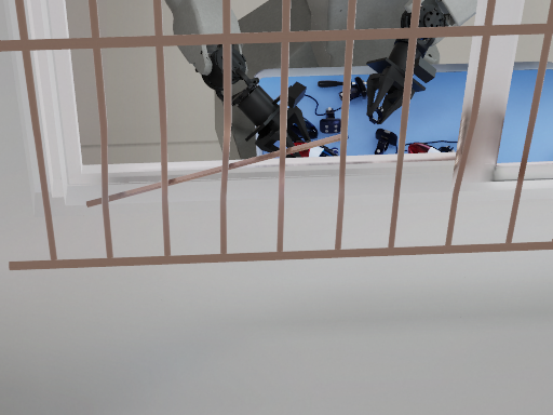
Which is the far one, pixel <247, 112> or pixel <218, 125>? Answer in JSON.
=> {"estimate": "pixel <218, 125>"}
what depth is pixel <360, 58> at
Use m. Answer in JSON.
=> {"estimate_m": 3.84}
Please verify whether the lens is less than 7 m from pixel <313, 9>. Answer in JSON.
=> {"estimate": true}
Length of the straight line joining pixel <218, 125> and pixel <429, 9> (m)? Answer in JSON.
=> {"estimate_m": 0.99}
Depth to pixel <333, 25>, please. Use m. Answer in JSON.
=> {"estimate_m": 3.74}
